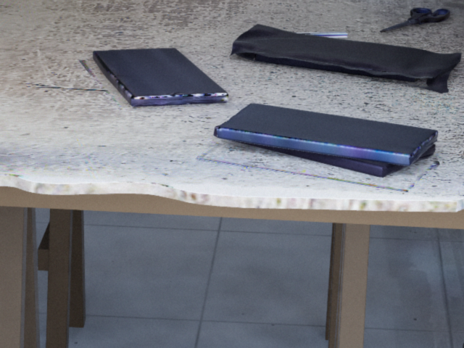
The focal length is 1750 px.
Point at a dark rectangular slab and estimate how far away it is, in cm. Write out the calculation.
Location: (254, 126)
Edge pixels: (228, 119), (427, 148)
Size in pixels = √((427 − 228)² + (148 − 119)²) = 201 px
Physical size ≈ 32.2 cm
Depth = focal length × physical size ÷ size in pixels = 1750 × 32.2 ÷ 201 = 280.3 cm
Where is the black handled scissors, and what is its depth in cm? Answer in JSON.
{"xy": [426, 17], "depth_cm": 362.3}
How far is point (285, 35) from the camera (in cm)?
341.1
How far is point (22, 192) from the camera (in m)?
2.737
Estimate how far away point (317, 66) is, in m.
3.252
